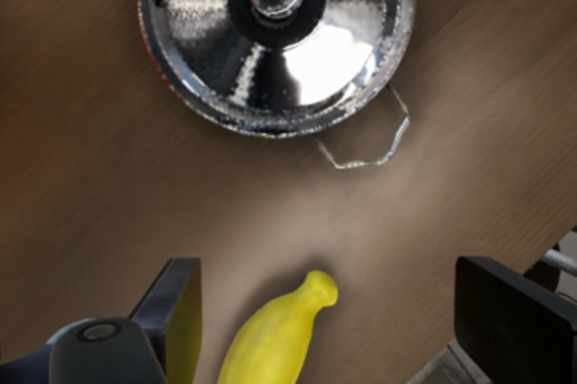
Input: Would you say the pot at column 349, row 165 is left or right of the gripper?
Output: Right.
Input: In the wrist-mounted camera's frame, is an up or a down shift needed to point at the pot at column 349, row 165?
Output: Up.
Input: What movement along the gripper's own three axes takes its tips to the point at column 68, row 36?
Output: Left 10.0cm, up 8.2cm, forward 7.3cm.
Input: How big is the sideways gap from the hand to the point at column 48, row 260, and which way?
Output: Left 11.1cm.
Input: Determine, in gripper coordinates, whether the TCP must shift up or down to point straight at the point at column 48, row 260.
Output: Down.
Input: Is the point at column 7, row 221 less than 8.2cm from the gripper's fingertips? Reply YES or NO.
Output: NO.
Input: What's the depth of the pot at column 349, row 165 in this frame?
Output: 15.6cm.
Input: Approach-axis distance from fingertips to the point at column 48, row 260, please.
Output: 7.5cm.
